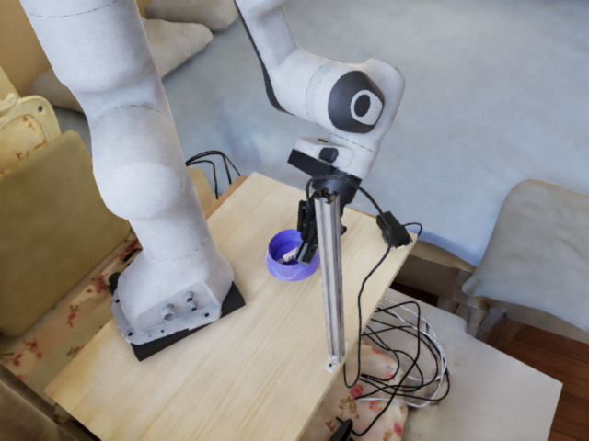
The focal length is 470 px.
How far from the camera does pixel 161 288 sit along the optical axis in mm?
768

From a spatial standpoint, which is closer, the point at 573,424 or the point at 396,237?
the point at 396,237

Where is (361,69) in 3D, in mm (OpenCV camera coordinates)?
(96, -218, 679)

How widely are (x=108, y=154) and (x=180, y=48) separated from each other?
1526 mm

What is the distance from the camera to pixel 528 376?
1.027 metres

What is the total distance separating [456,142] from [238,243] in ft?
2.831

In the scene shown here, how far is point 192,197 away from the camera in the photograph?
0.686 m

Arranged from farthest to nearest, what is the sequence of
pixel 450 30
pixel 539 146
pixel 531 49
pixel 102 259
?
pixel 450 30, pixel 531 49, pixel 539 146, pixel 102 259

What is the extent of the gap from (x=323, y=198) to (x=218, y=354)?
16.52 inches

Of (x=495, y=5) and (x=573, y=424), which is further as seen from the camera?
(x=495, y=5)

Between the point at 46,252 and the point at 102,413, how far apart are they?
52.7 centimetres

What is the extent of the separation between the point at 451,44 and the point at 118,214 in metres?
1.725

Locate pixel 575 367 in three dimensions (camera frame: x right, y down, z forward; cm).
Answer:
(85.3, 44.8, 143.1)

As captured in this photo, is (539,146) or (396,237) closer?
(396,237)

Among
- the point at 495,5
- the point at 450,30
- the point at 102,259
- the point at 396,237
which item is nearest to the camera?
the point at 396,237

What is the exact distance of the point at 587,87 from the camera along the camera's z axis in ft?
5.384

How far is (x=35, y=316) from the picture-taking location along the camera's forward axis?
1.151 m

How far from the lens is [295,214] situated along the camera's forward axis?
3.286 ft

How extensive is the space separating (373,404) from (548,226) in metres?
0.608

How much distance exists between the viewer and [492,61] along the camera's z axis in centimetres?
178.0

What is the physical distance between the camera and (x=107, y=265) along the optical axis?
4.185 ft

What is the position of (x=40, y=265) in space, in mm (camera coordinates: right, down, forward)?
(-603, 108, 1121)

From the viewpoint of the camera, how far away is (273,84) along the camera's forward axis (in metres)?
0.727
